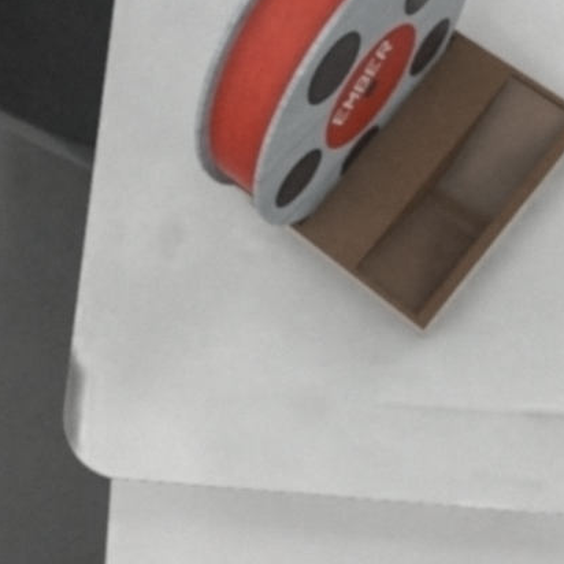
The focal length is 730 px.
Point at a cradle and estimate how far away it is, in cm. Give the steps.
Position in the image: (401, 225)
Endpoints: (350, 283), (519, 70)
Size in pixels = sqrt((519 - 350)^2 + (283 - 70)^2) = 272 px
Actual size ≈ 15.5 cm
Distance from the camera = focal length * actual size / size in pixels = 730 * 15.5 / 272 = 41.6 cm
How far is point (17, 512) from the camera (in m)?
1.224
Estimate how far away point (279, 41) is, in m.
0.301
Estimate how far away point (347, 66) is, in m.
0.323
